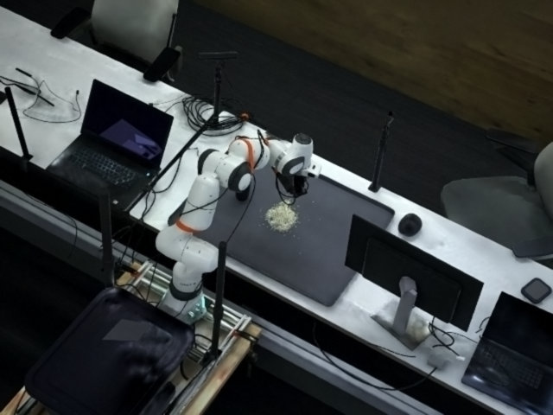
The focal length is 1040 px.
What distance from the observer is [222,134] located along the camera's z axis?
4.762 m

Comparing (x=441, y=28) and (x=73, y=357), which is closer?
(x=73, y=357)

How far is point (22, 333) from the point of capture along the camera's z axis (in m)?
4.874

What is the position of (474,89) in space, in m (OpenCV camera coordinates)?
(1.116, -0.664, 5.849)

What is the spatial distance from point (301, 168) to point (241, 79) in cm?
205.8

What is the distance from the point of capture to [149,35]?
518.2 centimetres

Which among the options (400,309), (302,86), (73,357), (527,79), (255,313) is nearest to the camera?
(73,357)

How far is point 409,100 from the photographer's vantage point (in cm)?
611.1

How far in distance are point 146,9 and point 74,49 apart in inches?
16.00

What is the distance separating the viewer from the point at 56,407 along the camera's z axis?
140.45 inches

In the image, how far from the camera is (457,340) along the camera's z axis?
163.64 inches

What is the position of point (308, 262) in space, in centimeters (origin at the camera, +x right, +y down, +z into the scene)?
(13.5, 22.9, 434.3)

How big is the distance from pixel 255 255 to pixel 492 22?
6.733 feet

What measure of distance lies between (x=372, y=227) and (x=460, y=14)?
81.04 inches

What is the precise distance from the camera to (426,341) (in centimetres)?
413.9

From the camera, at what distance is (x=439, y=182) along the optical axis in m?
5.707

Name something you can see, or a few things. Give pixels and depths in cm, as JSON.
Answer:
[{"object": "small rounded square slab", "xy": [532, 290], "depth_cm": 433.2}, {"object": "black laptop", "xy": [123, 143], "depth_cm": 458.0}, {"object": "black rounded rectangular panel", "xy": [57, 378], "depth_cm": 364.4}, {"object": "monitor", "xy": [389, 258], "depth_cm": 395.9}, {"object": "black computer mouse", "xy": [404, 228], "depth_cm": 445.6}]

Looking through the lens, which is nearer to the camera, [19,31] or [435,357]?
[435,357]
